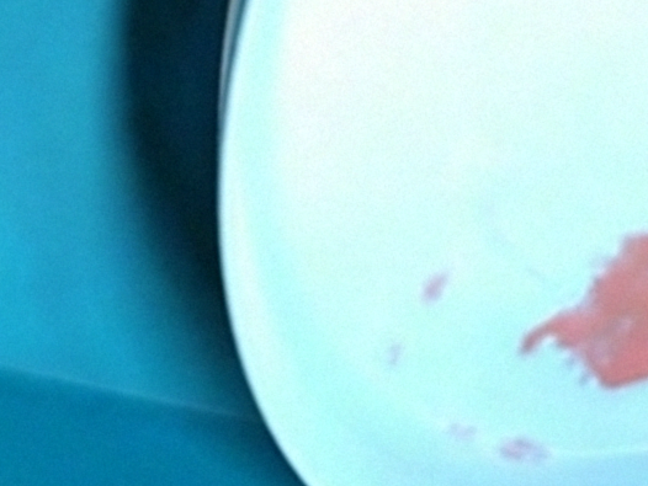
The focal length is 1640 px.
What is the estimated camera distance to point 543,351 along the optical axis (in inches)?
9.25

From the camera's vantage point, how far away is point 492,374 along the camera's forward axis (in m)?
0.23

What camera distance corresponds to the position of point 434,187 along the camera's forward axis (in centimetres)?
20.9

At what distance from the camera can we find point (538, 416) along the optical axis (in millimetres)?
243

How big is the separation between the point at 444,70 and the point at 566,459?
78 millimetres

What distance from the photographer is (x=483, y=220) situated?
0.22m

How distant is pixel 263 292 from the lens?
0.655 feet

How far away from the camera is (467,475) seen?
0.783 ft

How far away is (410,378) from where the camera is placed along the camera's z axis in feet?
0.74

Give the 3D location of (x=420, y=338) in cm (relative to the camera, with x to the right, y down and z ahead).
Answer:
(1.3, 1.3, 22.3)

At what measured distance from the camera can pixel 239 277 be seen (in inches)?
7.01

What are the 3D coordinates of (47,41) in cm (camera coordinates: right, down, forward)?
(-3.1, -2.2, 18.1)

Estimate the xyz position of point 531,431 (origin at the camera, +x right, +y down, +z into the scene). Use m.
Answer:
(0.031, 0.028, 0.244)
